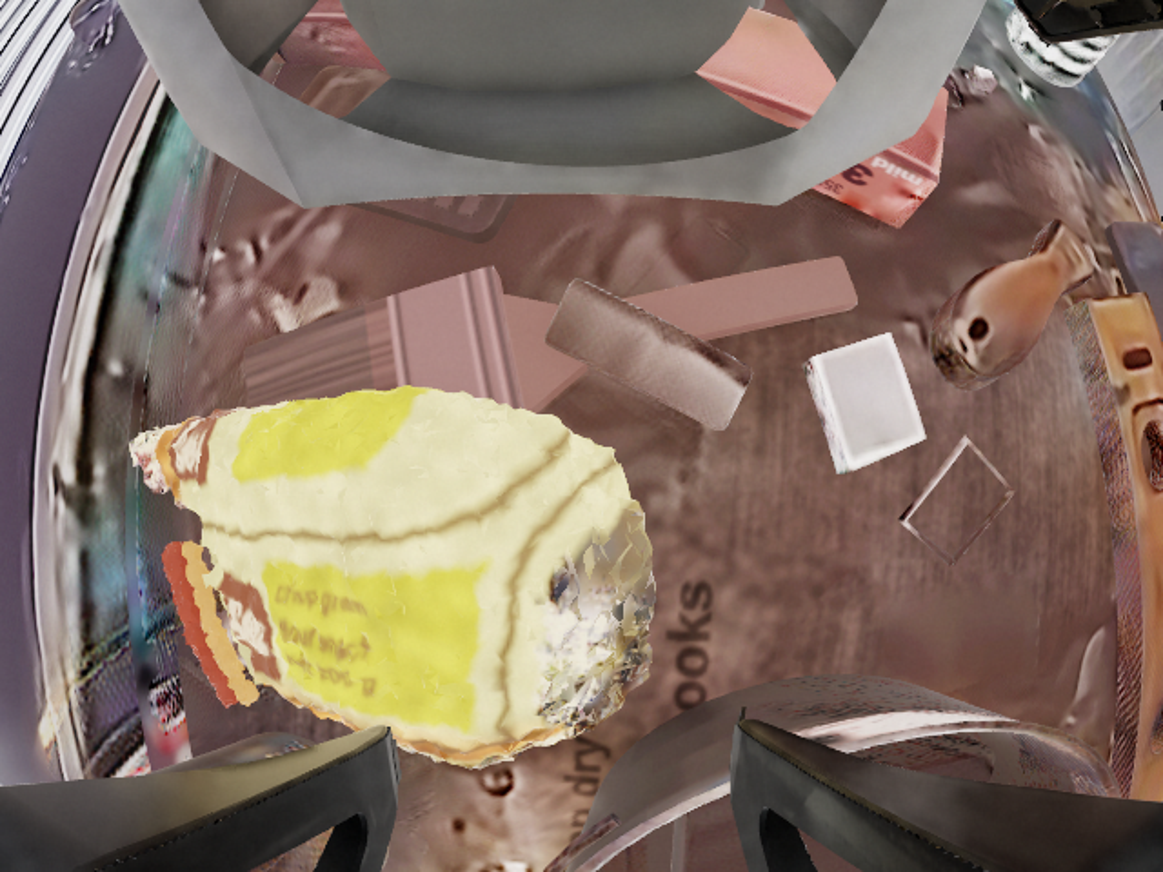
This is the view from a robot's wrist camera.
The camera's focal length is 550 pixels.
The z-distance from the camera to the small white block @ (891,420) is 18.1cm.
Between the yellow snack packet @ (409,540) and the small rectangular bar @ (624,351), the distance is 9.3cm.
The span of the small rectangular bar @ (624,351) from edge to edge is 2.5cm.
